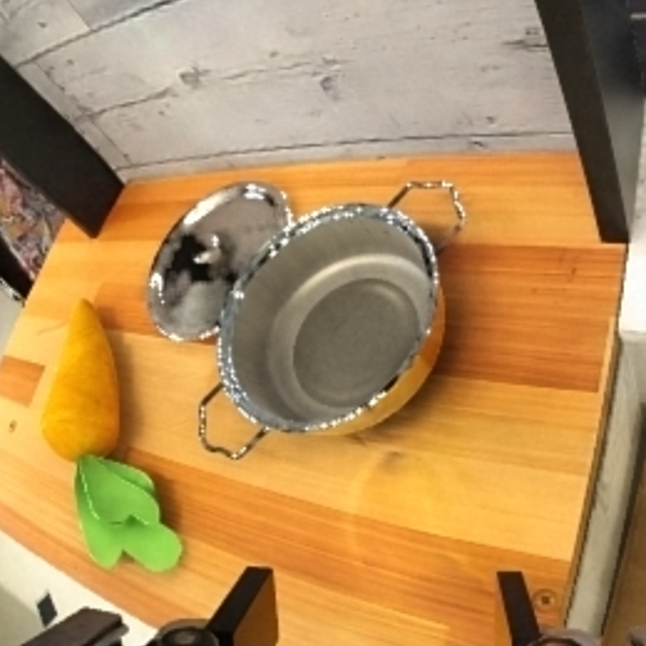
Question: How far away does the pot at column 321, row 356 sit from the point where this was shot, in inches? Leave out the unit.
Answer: 10.8

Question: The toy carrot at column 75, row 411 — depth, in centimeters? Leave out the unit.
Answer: 29.6

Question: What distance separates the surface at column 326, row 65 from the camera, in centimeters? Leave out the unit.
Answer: 26.9

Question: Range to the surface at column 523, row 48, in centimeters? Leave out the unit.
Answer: 21.8

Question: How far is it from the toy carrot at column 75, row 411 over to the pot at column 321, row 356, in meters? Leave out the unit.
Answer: 0.125

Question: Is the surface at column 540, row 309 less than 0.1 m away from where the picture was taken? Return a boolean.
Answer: False

